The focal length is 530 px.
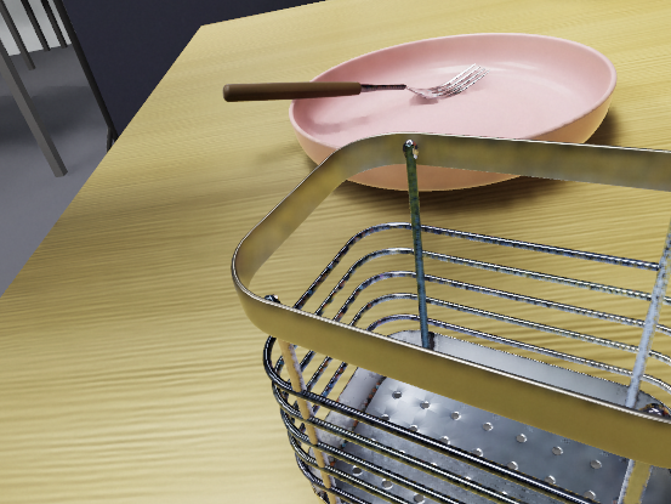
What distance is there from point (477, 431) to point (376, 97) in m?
0.307

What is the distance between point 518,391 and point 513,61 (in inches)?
15.23

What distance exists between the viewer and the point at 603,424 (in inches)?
2.94

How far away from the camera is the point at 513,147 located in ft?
0.443

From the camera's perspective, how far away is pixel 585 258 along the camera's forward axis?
14.2 cm

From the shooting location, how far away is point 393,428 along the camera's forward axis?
0.353 ft

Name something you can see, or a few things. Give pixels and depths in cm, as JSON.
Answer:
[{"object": "fork", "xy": [283, 90], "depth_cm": 35.9}]

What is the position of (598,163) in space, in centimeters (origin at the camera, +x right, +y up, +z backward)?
(6.1, 2.1, -12.7)

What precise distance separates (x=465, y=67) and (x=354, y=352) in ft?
1.272

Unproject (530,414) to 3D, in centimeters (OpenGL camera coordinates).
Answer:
(2.9, -2.4, -8.1)

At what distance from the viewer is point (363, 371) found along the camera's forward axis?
189 mm

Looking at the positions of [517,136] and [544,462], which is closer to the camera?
[544,462]

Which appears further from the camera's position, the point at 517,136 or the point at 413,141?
the point at 517,136

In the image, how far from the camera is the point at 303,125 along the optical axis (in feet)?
1.235

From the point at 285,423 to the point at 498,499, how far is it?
5.5cm

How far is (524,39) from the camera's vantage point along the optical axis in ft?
1.312

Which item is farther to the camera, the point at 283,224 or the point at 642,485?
the point at 283,224

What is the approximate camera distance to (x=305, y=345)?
0.332 ft
